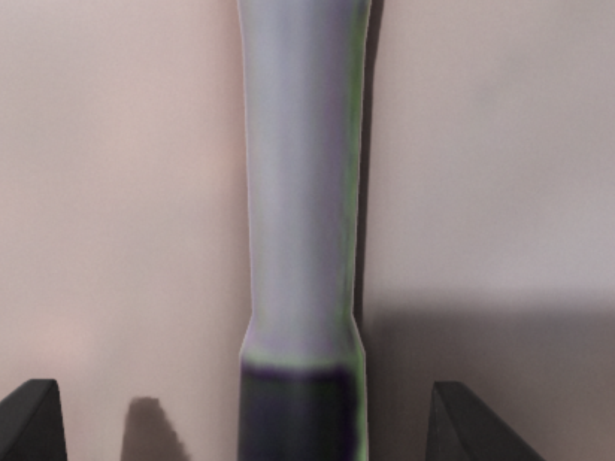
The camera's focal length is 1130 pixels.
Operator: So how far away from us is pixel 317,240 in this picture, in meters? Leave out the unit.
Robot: 0.128
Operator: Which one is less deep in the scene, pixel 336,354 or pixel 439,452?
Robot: pixel 439,452
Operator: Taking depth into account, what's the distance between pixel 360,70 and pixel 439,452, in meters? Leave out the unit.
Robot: 0.045
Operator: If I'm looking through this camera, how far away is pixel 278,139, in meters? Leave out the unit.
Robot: 0.127
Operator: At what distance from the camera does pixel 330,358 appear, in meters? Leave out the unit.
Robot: 0.129
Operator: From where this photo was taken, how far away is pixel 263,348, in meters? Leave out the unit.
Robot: 0.130
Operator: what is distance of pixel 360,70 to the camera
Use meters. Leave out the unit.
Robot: 0.130
